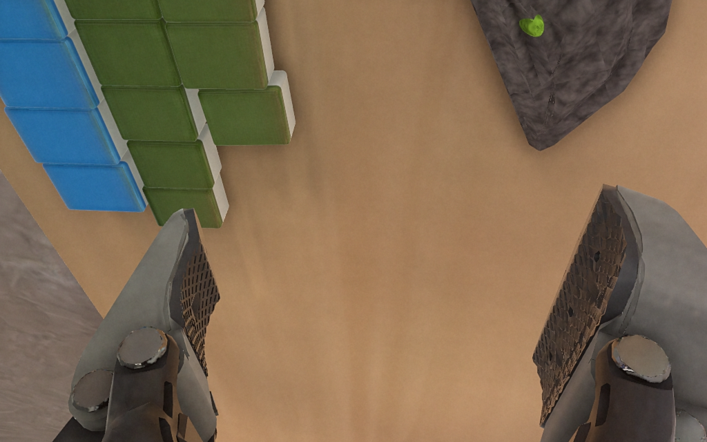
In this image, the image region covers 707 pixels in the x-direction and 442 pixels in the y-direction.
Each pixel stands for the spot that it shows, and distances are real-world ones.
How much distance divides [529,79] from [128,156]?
19.0 centimetres

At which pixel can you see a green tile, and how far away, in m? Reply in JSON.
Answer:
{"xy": [144, 53], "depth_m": 0.199}

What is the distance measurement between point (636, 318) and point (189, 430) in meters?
0.073

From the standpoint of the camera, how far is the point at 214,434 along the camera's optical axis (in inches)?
4.05

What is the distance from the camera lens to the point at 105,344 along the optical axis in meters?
0.093

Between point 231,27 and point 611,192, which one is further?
point 231,27

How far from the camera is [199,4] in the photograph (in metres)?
0.183

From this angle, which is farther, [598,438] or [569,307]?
[569,307]

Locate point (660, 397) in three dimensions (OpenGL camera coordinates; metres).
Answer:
(0.041, -0.024, -0.066)

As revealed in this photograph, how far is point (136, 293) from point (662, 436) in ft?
0.304

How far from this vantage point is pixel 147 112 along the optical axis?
0.219 metres

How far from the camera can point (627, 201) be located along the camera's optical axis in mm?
88

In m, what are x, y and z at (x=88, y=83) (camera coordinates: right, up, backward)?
(-0.113, 0.059, -0.210)

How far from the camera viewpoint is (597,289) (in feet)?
0.311

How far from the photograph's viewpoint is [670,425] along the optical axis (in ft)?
0.212

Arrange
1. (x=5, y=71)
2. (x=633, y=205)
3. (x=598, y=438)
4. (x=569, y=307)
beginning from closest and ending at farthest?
(x=598, y=438) → (x=633, y=205) → (x=569, y=307) → (x=5, y=71)

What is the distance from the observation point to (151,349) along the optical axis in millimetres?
81
